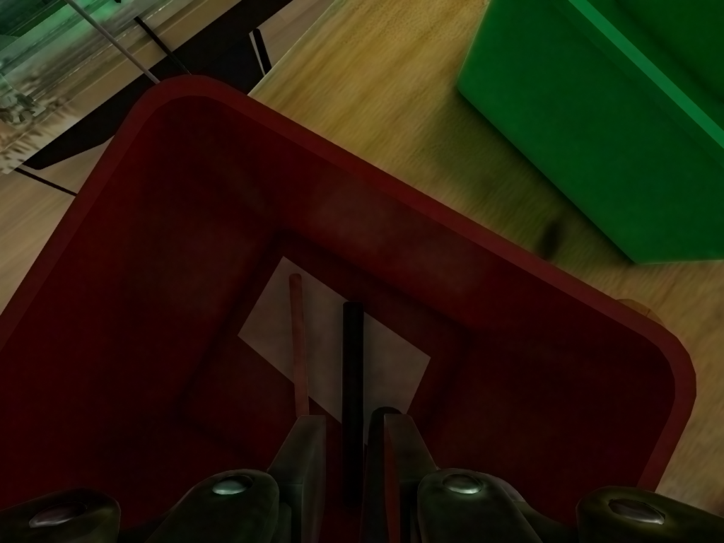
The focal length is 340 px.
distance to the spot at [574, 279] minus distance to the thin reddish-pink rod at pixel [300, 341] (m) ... -0.080
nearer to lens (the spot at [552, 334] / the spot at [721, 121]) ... spot at [552, 334]
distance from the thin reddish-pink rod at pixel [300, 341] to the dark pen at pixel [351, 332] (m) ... 0.024
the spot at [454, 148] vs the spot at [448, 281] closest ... spot at [448, 281]
